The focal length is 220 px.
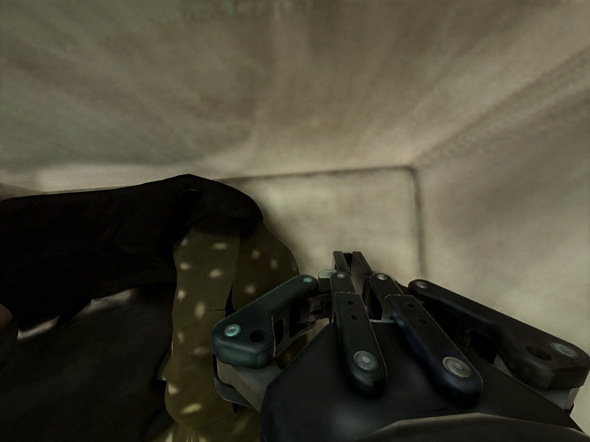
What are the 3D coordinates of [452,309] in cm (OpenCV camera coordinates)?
(7.0, 4.0, 9.9)

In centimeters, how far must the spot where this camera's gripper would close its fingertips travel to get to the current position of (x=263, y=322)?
9.7

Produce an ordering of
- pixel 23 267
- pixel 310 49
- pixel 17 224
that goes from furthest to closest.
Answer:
pixel 17 224 > pixel 23 267 > pixel 310 49

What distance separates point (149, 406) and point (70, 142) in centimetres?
16.4

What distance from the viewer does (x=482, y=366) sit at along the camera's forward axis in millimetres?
71

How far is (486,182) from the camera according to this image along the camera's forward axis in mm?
140

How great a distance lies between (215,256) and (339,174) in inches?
5.15

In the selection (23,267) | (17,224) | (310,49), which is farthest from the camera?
(17,224)

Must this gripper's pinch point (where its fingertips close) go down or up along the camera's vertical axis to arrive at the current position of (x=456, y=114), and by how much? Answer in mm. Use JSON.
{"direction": "up", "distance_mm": 91}

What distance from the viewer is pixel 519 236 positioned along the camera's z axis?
124mm

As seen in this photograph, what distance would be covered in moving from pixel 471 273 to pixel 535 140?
0.291 feet

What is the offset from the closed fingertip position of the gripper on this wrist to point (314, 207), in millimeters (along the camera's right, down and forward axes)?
(-20, -44, 39)

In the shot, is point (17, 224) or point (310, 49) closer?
point (310, 49)

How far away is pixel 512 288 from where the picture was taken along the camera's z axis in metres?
0.130

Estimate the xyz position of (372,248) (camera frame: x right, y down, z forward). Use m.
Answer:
(0.072, 0.026, 0.205)

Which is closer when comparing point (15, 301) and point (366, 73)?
point (366, 73)

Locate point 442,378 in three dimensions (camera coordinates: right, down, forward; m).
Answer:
(0.040, 0.043, 0.060)

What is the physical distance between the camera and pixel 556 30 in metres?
0.073

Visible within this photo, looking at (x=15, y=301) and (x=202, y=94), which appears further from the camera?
(x=15, y=301)

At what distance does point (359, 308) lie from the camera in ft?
0.288

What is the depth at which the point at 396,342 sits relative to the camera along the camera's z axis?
0.080 metres

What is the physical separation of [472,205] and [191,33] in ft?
0.588

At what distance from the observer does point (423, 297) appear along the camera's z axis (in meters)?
0.107

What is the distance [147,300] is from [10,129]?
0.125m

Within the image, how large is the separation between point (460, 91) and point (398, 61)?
0.045m

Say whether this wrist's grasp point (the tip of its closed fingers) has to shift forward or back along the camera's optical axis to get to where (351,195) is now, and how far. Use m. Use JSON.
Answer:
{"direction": "forward", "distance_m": 0.040}

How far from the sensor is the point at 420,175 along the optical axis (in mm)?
198
